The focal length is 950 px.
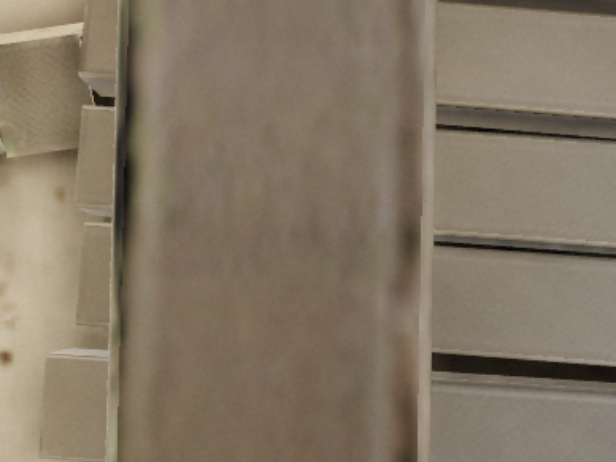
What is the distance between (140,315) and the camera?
0.216ft

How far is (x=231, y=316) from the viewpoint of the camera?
6.6cm

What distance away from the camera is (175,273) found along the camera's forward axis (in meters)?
0.066

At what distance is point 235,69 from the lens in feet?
0.219

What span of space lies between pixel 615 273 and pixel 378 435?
149 millimetres

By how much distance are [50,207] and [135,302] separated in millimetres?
170

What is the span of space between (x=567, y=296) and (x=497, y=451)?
0.118 feet

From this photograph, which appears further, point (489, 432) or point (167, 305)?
point (489, 432)

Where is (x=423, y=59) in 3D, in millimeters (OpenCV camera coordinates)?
(8, -12, 67)

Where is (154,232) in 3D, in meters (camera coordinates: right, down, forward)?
(-0.011, 0.000, 0.066)

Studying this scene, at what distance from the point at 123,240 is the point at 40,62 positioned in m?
0.165

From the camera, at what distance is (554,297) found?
0.202m

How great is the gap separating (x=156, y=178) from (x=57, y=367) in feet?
0.483

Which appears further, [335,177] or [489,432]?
[489,432]

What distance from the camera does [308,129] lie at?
66mm

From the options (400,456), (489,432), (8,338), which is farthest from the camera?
(8,338)

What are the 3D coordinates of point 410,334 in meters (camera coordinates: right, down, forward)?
(0.007, 0.007, 0.066)

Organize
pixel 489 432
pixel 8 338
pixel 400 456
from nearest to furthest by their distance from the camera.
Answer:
pixel 400 456, pixel 489 432, pixel 8 338

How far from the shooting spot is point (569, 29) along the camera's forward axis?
0.206m

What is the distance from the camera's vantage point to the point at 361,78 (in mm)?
67

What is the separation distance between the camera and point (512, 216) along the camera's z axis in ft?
0.668

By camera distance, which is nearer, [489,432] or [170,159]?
[170,159]

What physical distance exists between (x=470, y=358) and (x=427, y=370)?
0.163 m
